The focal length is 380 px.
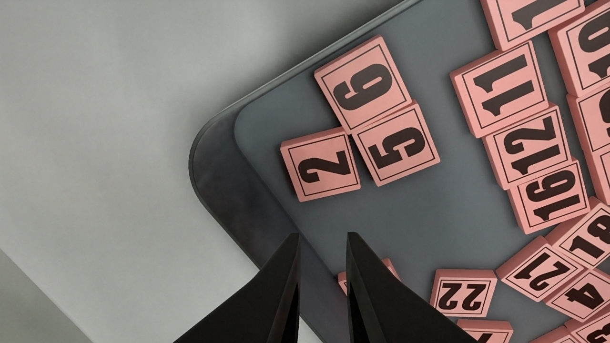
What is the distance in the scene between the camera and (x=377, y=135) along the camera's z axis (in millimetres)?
161

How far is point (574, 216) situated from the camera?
0.579ft

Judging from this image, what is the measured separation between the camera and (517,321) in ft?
0.729

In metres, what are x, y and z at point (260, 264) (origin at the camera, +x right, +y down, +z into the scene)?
(-0.019, 0.039, 0.160)

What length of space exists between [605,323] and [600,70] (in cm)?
15.2

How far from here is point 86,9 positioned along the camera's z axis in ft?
0.500

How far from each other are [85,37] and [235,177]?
3.36 inches

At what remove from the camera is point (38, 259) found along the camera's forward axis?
0.219 meters

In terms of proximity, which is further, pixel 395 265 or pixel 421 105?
pixel 395 265

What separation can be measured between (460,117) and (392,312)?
0.121 metres

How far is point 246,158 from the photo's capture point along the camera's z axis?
0.178 metres

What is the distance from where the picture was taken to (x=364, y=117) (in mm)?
158

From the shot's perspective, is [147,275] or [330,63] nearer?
[330,63]

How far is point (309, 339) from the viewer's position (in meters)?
0.245

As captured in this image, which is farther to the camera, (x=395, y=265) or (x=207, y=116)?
(x=395, y=265)

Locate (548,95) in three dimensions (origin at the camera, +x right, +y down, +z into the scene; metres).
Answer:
(0.102, -0.032, 0.157)

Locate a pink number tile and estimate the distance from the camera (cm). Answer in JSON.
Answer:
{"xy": [327, 169], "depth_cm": 17.0}

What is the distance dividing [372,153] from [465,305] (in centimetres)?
10.9
